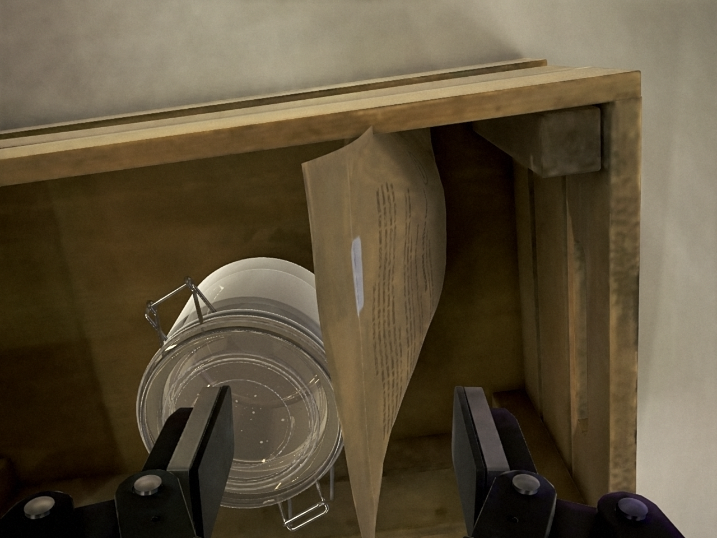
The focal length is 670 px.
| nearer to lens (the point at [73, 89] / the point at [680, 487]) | the point at [73, 89] |
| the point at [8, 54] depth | 34.0 cm |
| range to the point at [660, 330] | 39.7 cm |
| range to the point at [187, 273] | 37.2 cm |
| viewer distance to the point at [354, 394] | 19.9 cm |
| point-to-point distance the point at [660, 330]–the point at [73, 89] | 35.5 cm |
